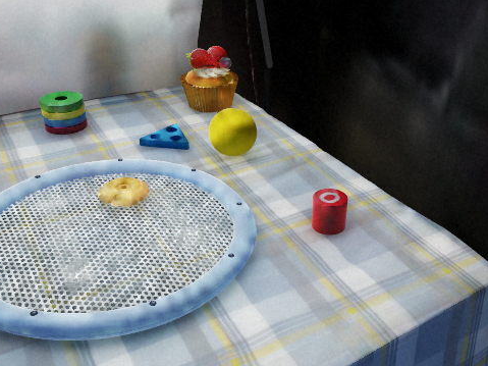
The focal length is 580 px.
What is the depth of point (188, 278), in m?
0.413
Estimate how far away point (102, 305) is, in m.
0.385
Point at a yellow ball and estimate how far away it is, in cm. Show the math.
Position in the image: (239, 137)
Endpoints: (209, 132), (256, 132)
Apparent span = 256 - 209 = 47 px
Actual span ~ 4.8 cm
Depth = focal length * actual span / apparent span = 580 * 4.8 / 47 = 59.2 cm
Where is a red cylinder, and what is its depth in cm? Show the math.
Position in the image: (322, 216)
Endpoints: (327, 235), (331, 188)
Apparent span = sqrt((331 - 327)**2 + (235 - 188)**2) = 47 px
Actual span ~ 4.0 cm
Depth = focal length * actual span / apparent span = 580 * 4.0 / 47 = 49.4 cm
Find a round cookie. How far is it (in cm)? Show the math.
Position in the image: (118, 191)
Endpoints: (99, 192), (149, 192)
Apparent span = 149 - 99 = 50 px
Actual span ~ 4.2 cm
Depth = focal length * actual span / apparent span = 580 * 4.2 / 50 = 48.7 cm
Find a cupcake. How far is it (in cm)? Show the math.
Position in the image: (215, 80)
Endpoints: (183, 88), (232, 71)
Apparent span = sqrt((232 - 183)**2 + (88 - 71)**2) = 52 px
Actual span ~ 6.3 cm
Depth = focal length * actual span / apparent span = 580 * 6.3 / 52 = 70.3 cm
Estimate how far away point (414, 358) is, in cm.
40.8
